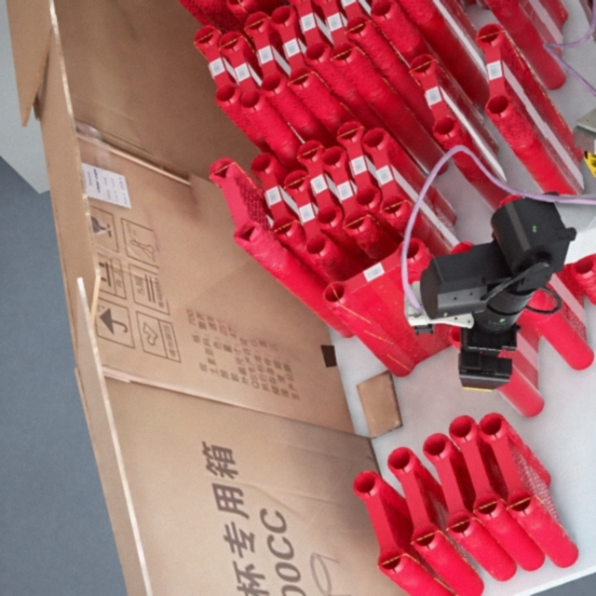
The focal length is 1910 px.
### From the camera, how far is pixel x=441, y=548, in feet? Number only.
7.8

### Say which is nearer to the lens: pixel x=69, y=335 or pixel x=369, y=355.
pixel x=369, y=355

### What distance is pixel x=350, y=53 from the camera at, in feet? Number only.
8.4

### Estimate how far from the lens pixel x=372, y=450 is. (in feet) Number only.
8.7

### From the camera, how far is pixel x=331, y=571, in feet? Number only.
8.0

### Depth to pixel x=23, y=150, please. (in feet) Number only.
13.0

